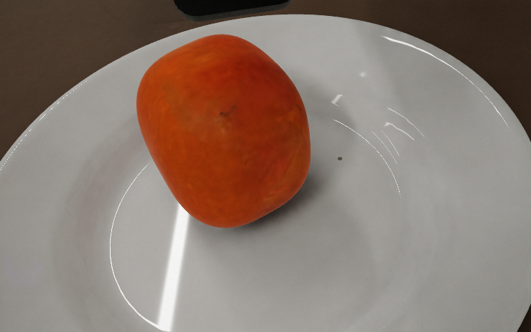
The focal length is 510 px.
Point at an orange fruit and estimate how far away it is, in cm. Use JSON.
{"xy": [214, 108], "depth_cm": 17.2}
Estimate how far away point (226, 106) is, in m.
0.173
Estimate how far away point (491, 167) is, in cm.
19.5
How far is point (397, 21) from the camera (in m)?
0.318
